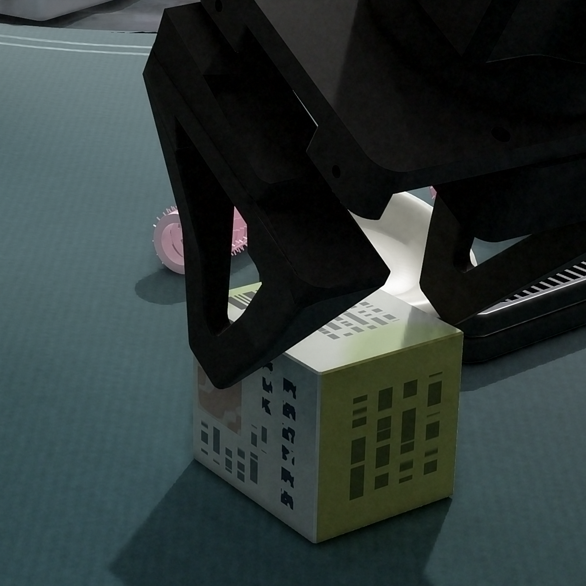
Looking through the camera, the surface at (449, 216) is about 437 mm away.
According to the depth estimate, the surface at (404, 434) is 423 mm from the camera.
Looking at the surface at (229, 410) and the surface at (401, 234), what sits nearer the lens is the surface at (229, 410).
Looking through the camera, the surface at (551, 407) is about 489 mm away.
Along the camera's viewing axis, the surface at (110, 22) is 884 mm out.
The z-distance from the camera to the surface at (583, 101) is 342 mm.
